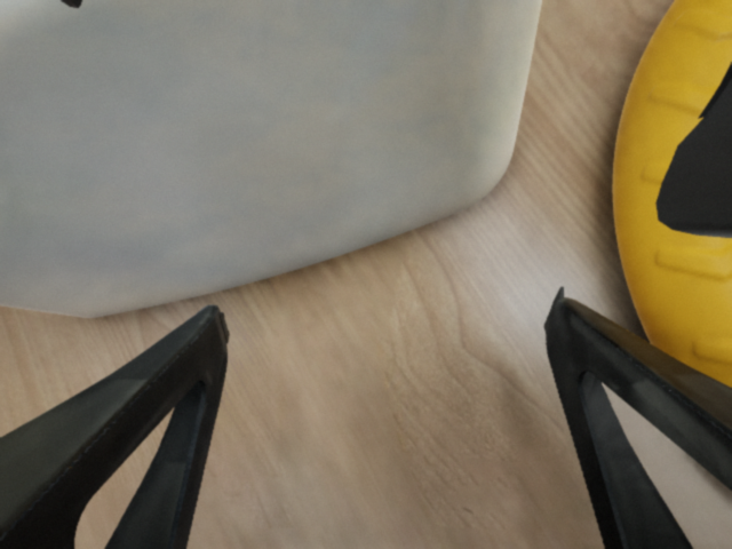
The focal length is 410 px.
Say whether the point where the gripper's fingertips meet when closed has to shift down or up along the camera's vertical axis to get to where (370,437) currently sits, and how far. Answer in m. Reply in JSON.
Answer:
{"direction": "down", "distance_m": 0.056}

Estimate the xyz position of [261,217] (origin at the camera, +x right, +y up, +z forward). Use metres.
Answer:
(-0.035, 0.019, 0.137)

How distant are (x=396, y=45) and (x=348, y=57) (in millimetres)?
10

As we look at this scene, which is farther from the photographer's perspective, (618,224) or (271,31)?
(618,224)

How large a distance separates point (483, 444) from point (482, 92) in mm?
127

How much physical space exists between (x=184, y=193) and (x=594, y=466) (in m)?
0.123

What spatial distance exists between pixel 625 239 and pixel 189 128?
14.1 cm

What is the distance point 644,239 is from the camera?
13.4 cm

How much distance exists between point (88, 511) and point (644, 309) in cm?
24.9

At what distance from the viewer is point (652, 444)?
149 millimetres

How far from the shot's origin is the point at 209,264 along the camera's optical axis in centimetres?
16.3

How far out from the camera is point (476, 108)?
0.113m

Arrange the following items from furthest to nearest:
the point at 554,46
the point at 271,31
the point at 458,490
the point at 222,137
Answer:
the point at 554,46, the point at 458,490, the point at 222,137, the point at 271,31

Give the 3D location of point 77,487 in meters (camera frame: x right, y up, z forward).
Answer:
(-0.038, -0.028, 0.054)

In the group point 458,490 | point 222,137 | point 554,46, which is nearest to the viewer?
point 222,137

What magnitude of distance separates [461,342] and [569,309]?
0.244 ft

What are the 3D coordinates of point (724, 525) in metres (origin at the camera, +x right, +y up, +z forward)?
(0.123, -0.086, 0.140)

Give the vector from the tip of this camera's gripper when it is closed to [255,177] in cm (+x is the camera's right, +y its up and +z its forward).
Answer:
(-3.7, 3.9, 0.8)

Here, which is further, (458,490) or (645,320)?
(458,490)

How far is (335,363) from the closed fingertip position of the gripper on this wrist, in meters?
0.078

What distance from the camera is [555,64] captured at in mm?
183

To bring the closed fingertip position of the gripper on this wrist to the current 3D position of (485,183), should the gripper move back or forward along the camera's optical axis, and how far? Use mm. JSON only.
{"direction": "forward", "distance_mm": 56}

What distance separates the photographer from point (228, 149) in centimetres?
10.3

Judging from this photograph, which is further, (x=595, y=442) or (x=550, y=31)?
(x=550, y=31)

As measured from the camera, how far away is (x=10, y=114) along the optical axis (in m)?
0.080

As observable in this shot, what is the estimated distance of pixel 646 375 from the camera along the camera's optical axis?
0.072m

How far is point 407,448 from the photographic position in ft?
0.545
